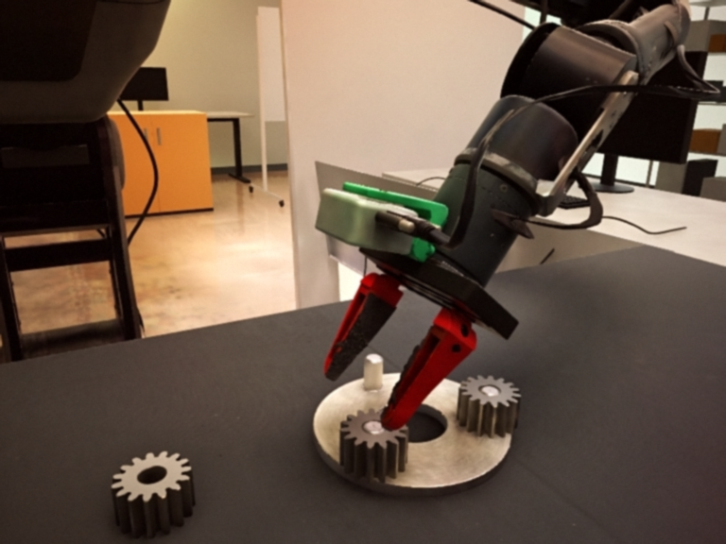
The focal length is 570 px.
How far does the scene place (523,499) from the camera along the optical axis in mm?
338

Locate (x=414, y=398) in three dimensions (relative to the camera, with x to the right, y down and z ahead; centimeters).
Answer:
(2.8, 6.9, 31.2)

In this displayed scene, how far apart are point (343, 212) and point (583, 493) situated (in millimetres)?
225

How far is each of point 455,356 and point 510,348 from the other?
0.23 metres

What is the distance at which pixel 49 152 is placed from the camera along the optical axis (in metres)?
0.72

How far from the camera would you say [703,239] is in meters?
1.46

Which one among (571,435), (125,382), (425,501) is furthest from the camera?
(125,382)

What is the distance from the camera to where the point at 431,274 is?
0.32 m

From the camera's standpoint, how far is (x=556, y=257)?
1360mm

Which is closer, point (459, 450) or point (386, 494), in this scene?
point (386, 494)

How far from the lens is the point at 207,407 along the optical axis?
426mm

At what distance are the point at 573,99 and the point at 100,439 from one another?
376 millimetres

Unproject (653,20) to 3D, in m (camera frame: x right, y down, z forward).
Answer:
(0.214, -0.185, 0.416)

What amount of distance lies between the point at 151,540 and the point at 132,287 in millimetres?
548

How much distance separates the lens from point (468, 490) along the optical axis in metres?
0.34

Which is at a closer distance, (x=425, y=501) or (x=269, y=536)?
(x=269, y=536)

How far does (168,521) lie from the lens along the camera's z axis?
305mm
